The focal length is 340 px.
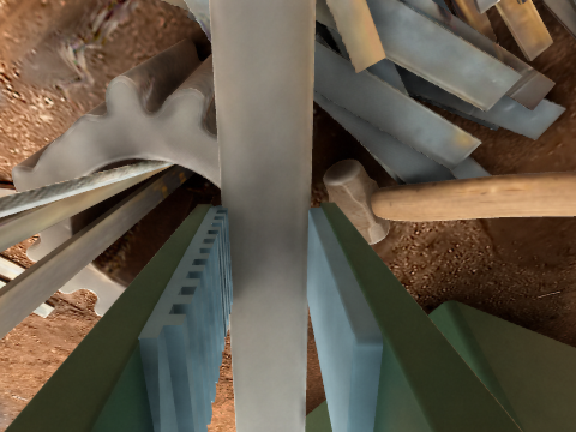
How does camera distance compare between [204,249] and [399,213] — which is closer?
[204,249]

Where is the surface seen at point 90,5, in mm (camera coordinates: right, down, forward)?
(-155, -165, 258)

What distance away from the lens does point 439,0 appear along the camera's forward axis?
0.845 feet

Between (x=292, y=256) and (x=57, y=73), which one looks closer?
(x=292, y=256)

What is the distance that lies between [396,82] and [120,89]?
210 millimetres

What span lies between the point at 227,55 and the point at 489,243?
17.02 inches

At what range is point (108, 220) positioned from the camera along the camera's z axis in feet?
0.751

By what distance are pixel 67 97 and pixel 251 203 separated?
0.317 metres

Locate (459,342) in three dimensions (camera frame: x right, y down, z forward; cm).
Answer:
(17.2, 12.8, 35.2)

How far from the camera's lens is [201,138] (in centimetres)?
17.5

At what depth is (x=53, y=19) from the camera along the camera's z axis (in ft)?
0.862

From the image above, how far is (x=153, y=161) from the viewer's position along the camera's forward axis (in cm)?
19.2

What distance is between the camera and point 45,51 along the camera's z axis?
0.278 metres

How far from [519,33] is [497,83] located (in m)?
0.035

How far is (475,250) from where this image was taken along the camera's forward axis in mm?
420

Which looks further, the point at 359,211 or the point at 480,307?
the point at 480,307

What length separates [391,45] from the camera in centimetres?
25.6

